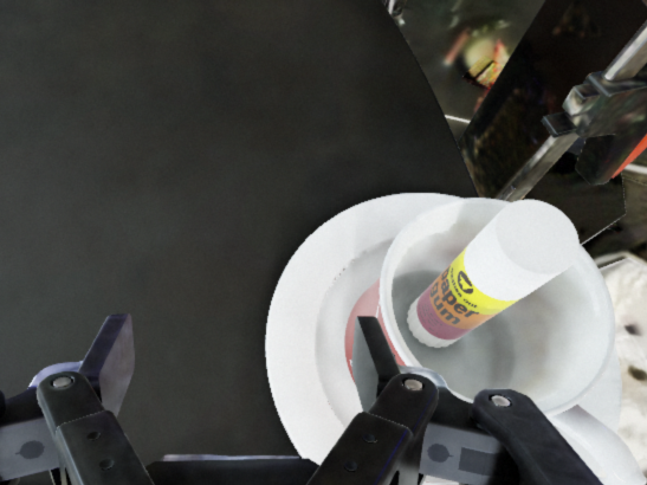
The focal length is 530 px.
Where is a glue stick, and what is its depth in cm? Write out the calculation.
Location: (439, 304)
Opposite edges: (431, 283), (476, 326)
Span in pixels = √((476 - 431)² + (326 - 283)²) = 62 px
Physical span ≈ 2.8 cm
Depth = focal length × physical span / span in pixels = 530 × 2.8 / 62 = 23.9 cm
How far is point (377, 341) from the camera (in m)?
0.155
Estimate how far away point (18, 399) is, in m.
0.134
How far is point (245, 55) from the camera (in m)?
0.385
